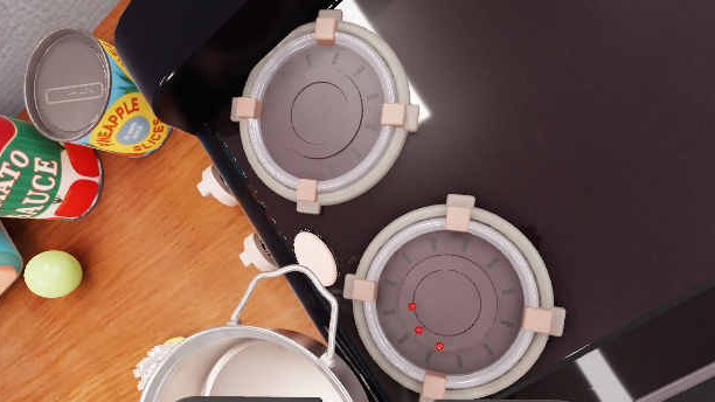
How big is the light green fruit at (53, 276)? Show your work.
True span ≈ 3.5 cm
Edge pixels: (53, 250), (53, 297)
Apparent span = 297 - 250 = 47 px
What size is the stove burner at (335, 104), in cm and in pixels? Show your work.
True span ≈ 8.7 cm
Edge pixels: (260, 179), (391, 49)
Apparent span = √((391 - 260)² + (179 - 49)²) = 185 px
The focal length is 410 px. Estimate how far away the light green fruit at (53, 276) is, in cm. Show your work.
Distance = focal length × true span / apparent span = 410 × 3.5 / 47 = 30.5 cm
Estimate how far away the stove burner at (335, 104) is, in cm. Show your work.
Distance = focal length × true span / apparent span = 410 × 8.7 / 185 = 19.3 cm
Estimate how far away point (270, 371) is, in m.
0.180
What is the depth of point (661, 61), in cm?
15.9
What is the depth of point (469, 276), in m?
0.179
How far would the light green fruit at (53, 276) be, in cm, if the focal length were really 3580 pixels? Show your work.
Distance = focal length × true span / apparent span = 3580 × 3.5 / 47 = 266.6 cm
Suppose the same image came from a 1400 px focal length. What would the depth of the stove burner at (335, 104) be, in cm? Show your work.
Distance = focal length × true span / apparent span = 1400 × 8.7 / 185 = 65.8 cm
